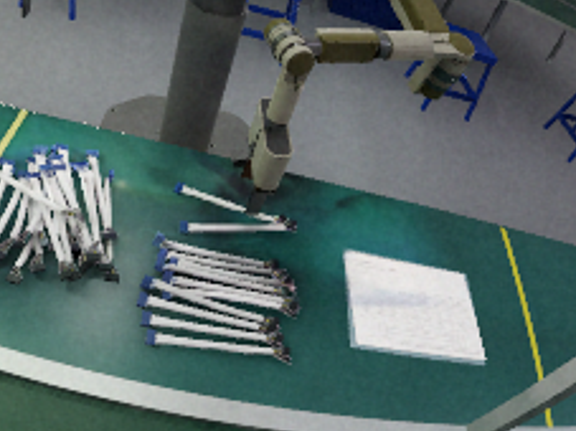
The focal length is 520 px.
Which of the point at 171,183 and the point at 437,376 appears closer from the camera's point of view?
the point at 437,376

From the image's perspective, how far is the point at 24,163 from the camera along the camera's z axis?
93.5 centimetres

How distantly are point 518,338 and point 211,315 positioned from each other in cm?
68.5

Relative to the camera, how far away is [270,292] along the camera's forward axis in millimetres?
938

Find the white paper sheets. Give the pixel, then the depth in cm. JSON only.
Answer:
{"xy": [394, 325], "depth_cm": 97.4}

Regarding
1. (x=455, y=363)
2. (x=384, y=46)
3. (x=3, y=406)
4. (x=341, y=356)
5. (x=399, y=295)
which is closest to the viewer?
(x=3, y=406)

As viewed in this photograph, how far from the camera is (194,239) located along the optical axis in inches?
37.76

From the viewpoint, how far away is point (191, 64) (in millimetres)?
1254

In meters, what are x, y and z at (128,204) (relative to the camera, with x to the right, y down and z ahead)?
(-0.307, -0.021, 0.960)

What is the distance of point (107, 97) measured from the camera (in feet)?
7.285

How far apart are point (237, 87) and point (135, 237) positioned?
1.785 meters

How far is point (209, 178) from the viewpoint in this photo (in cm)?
107.1

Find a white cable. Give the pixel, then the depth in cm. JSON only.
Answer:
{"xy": [85, 242], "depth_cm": 84.4}

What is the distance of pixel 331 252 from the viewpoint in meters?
1.048

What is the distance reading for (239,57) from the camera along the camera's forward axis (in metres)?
2.757

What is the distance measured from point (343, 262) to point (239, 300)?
0.820 feet

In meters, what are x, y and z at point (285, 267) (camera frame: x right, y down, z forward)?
(-0.004, 0.100, 0.987)

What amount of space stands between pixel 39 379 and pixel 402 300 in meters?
0.690

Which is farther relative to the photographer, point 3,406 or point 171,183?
point 171,183
